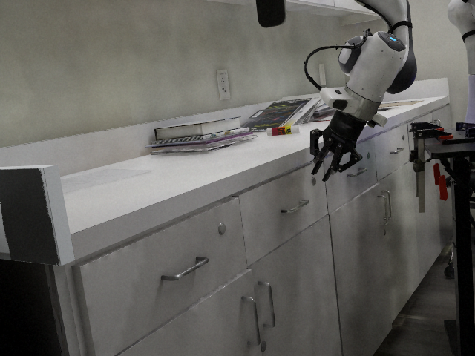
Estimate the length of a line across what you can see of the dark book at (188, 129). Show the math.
Real span: about 29.5 cm
Edges: (155, 133), (240, 123)
Span in the image = sqrt((240 - 155)^2 + (133 - 123)^2) = 86 px
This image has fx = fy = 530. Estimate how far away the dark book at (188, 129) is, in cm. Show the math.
Depth = focal length * real span / span in the image = 530 * 29.5 / 86 = 181.8 cm
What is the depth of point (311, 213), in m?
1.434
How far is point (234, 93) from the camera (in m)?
2.222
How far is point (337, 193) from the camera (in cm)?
158.9
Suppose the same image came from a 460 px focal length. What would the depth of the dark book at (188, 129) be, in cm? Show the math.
Depth = focal length * real span / span in the image = 460 * 29.5 / 86 = 157.8 cm
